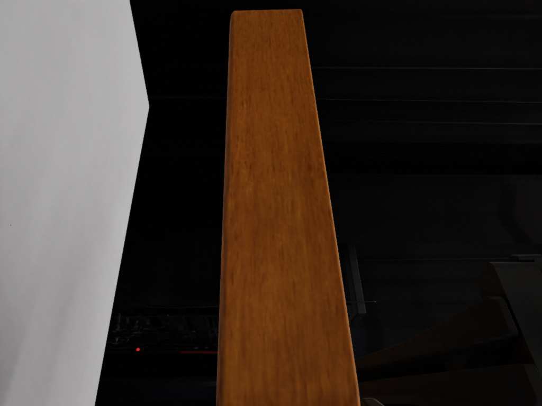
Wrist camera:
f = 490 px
### Could you check which is nearer to the camera, the spot at (17, 266) or the spot at (53, 277)? Return JSON.
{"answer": "spot at (17, 266)"}

### Tell me the distance from the viewpoint to the spot at (452, 71). (in cm) Return JSON.
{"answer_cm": 177.0}

### How far back from the lens is the spot at (157, 246), in cm? Return JSON.
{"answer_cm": 188.9}

### Of the spot at (256, 313) and the spot at (21, 300), which has the smaller depth? Return JSON.
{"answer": "spot at (256, 313)"}

### I need to know if the spot at (32, 169) is closer than 80 cm to the camera. Return JSON.
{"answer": true}

### In three-dimensional space, how far apart are the spot at (17, 266) and the spot at (256, 313), in cm? Return JSON.
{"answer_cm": 28.2}

### What is the direct line distance between the spot at (32, 169) and the spot at (452, 71), in cm? Return JSON.
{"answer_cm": 171.4}

